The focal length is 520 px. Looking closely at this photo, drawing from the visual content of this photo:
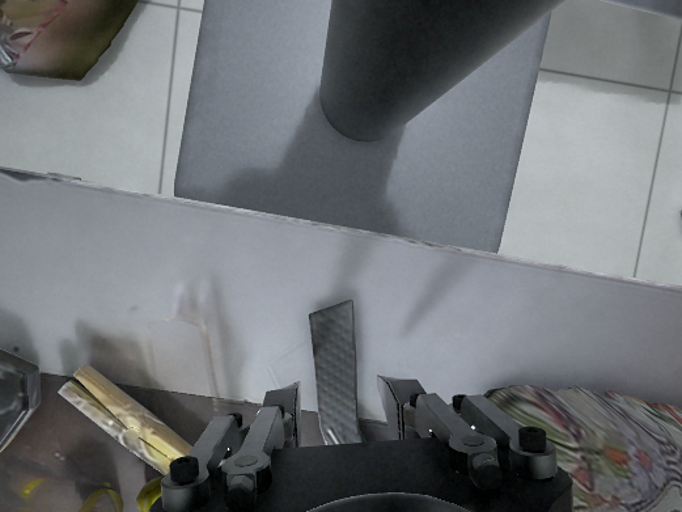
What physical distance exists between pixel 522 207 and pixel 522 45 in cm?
36.2

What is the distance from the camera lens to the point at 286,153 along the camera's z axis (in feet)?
2.370

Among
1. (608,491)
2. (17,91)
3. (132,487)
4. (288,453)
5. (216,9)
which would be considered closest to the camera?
(288,453)

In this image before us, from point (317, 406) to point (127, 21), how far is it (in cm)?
91.6

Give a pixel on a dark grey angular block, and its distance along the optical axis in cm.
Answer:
(8, 398), 21.9 cm

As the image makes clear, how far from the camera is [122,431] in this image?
22.6 centimetres

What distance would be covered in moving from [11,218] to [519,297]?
0.228m

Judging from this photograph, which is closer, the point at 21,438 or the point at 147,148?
the point at 21,438

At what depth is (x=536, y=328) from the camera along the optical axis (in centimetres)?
24.7

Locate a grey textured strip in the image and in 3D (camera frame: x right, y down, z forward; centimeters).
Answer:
(333,355), at (-0.4, 4.5, 23.7)

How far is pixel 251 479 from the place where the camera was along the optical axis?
11.2cm

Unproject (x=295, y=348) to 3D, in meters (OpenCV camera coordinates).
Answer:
(-0.021, 0.043, 0.240)

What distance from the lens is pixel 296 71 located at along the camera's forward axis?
2.336 feet

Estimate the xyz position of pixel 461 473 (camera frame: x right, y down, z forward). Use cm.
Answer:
(2.7, 4.9, 11.7)

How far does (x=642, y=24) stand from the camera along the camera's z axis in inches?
39.12

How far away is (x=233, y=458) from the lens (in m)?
0.119

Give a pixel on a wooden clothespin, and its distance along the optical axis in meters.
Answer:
[151, 441], 0.227 meters

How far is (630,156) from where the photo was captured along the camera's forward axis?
101.9cm

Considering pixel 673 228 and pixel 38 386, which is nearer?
pixel 38 386

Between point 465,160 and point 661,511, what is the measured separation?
1.897 feet
